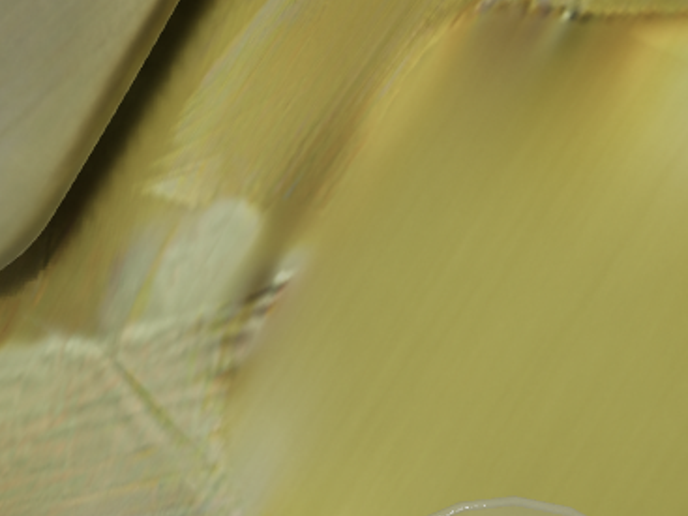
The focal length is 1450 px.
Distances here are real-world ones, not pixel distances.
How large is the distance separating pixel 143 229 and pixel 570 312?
16.3 centimetres

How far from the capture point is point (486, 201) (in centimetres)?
38.1

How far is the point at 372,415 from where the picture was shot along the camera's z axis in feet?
1.25

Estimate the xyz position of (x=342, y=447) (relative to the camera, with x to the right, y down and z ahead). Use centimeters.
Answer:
(0.0, 5.0, 38.4)

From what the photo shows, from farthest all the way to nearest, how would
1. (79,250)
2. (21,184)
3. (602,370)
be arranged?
(79,250), (21,184), (602,370)

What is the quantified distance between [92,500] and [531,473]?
0.15 m

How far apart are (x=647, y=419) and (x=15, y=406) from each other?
0.740 ft

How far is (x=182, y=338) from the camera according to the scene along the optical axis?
0.43 metres

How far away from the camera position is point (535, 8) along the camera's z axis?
1.285 ft

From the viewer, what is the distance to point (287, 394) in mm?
402

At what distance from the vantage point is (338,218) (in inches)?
16.21

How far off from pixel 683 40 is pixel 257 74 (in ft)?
0.48

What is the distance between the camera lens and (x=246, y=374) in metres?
0.41

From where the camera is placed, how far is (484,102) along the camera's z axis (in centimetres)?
39.2

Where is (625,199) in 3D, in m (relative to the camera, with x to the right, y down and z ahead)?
(0.069, -0.014, 0.354)

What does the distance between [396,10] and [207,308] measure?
0.343ft

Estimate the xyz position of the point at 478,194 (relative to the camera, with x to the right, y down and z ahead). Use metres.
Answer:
(0.036, -0.017, 0.383)

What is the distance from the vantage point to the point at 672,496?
12.65 inches

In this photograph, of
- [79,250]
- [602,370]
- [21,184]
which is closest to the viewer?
[602,370]

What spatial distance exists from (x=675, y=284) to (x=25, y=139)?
207 mm

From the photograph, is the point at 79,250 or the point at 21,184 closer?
the point at 21,184
